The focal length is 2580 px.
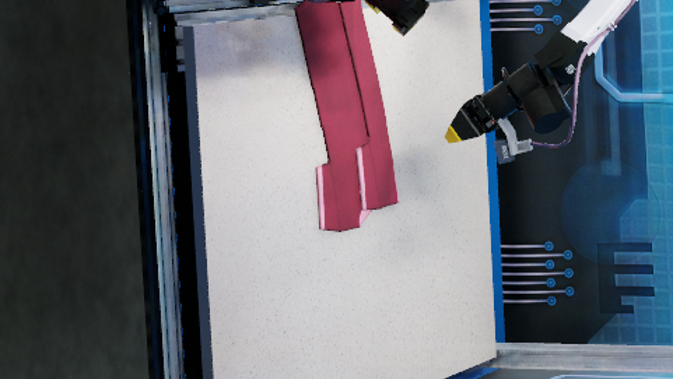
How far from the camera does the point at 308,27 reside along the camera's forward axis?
4369 millimetres

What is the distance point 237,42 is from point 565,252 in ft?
3.808

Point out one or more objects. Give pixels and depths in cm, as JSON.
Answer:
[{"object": "shirt", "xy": [350, 70], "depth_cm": 450.8}]

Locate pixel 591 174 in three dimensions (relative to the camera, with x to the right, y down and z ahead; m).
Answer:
(0.497, -0.030, 5.037)

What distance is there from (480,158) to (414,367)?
1.613 feet

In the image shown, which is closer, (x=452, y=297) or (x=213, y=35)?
(x=213, y=35)

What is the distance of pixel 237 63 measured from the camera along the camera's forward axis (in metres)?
4.159

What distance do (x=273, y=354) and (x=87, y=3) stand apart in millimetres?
1213

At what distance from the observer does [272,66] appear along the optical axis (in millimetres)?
4264

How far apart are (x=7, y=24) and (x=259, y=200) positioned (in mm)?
951

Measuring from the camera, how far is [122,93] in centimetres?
532.4

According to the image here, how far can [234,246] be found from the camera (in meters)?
4.147

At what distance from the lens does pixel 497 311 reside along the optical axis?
5.157m

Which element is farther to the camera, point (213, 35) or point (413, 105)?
point (413, 105)

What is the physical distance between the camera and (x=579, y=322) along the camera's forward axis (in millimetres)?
5080

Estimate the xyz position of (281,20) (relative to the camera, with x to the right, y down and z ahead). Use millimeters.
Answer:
(-91, -281, 4296)

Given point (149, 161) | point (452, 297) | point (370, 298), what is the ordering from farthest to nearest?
point (452, 297) → point (370, 298) → point (149, 161)

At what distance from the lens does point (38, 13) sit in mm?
5051
